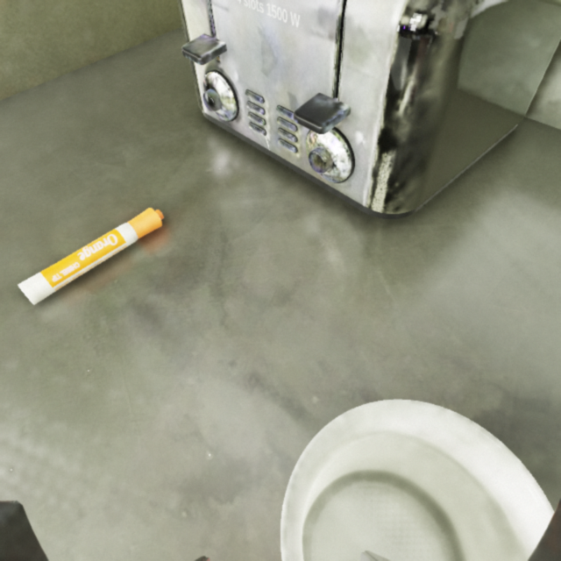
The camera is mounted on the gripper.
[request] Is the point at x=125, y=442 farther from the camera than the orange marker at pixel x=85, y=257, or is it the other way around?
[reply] orange marker at pixel x=85, y=257
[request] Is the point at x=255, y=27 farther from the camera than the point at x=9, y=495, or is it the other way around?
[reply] point at x=255, y=27
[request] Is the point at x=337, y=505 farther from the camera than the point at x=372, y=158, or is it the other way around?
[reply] point at x=372, y=158
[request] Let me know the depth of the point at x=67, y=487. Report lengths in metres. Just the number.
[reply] 0.23
